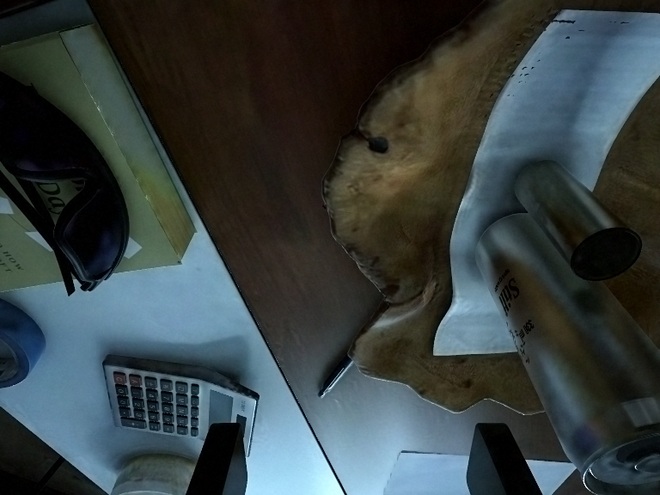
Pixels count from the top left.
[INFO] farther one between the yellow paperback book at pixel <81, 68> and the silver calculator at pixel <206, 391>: the silver calculator
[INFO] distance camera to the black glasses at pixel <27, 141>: 20 cm
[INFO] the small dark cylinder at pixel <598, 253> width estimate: 3 cm
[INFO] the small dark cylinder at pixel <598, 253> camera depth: 19 cm
